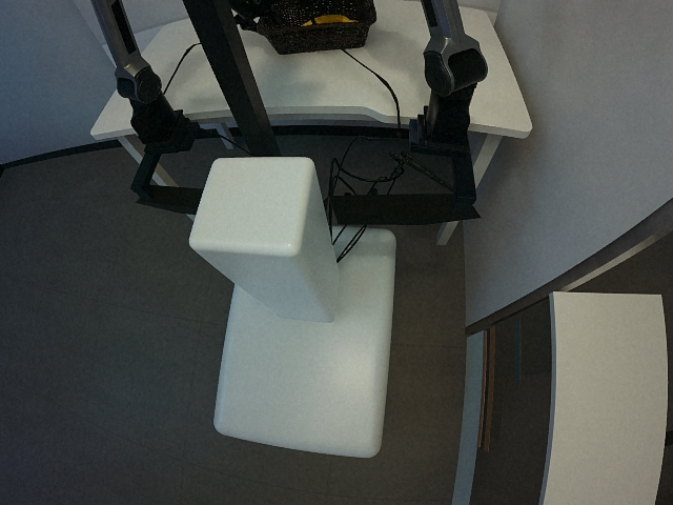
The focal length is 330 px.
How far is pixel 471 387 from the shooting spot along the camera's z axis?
1024 millimetres

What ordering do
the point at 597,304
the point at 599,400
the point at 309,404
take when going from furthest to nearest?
the point at 309,404
the point at 597,304
the point at 599,400

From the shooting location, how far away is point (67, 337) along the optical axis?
129.0cm

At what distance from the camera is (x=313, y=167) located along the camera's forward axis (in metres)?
0.474

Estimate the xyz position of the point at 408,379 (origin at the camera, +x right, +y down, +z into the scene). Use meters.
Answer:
(0.267, 0.470, 1.137)

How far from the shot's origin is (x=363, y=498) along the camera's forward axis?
3.204 ft

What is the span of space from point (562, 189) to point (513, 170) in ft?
0.910

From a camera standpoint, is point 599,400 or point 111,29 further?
point 599,400

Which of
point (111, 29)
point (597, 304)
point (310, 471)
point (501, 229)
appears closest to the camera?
point (111, 29)

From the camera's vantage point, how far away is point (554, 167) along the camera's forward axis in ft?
1.981

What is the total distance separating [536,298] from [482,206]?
0.525 meters

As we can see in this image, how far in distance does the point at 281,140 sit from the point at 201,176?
17.82 inches

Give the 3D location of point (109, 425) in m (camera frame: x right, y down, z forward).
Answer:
(-1.050, 0.801, 1.118)

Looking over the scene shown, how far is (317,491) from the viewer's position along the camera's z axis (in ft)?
3.274

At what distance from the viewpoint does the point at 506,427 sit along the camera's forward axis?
687 mm

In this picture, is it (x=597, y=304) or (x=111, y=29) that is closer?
(x=111, y=29)

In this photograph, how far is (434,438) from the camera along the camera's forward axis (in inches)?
41.06

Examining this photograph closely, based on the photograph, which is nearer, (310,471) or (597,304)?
(597,304)

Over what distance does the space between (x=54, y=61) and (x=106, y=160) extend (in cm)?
77.5

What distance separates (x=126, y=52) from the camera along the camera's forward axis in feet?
1.450

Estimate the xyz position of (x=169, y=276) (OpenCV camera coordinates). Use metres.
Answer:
(-0.763, 0.108, 1.369)

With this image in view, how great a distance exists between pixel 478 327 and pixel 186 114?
43.26 inches

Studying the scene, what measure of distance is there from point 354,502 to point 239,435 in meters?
0.556
